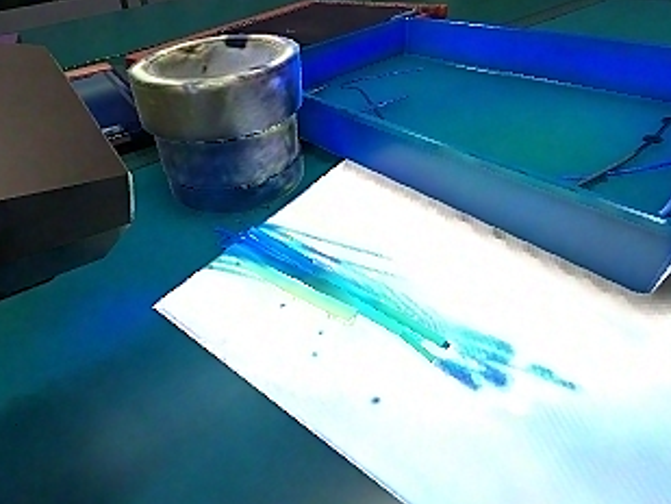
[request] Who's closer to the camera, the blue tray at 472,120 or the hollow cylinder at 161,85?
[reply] The hollow cylinder
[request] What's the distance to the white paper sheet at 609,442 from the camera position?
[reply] About 6.8 inches
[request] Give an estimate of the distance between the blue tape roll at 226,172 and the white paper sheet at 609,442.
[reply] About 8.2 inches
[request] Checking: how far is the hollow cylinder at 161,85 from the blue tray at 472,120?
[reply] About 9.9 inches
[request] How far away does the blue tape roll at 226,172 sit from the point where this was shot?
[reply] About 10.0 inches
